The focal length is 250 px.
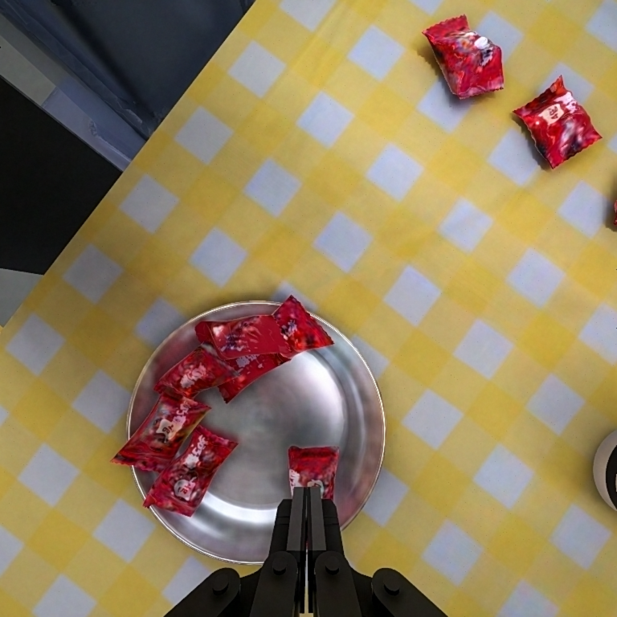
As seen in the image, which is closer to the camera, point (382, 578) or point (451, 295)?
point (382, 578)

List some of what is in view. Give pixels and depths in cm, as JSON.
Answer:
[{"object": "red wrapped candy", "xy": [235, 336], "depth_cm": 12.3}]

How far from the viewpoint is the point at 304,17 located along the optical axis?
15.7cm

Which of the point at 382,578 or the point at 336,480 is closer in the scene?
the point at 382,578

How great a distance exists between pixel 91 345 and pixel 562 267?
0.960 ft

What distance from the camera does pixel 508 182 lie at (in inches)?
6.04

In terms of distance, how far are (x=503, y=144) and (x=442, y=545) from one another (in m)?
0.248

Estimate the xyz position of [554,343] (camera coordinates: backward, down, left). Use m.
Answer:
(-0.150, 0.021, -0.150)

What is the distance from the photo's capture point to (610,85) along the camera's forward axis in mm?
156

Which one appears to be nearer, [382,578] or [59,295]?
[382,578]

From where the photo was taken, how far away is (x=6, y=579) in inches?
5.68

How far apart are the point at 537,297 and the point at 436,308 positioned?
0.063 metres

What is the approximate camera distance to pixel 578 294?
0.496ft

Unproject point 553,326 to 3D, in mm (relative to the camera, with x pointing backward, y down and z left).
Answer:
(-151, 11, -150)

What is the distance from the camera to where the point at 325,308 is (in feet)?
0.493

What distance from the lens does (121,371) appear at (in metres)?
0.149

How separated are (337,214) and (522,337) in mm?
137

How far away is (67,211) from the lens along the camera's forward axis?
24.4cm
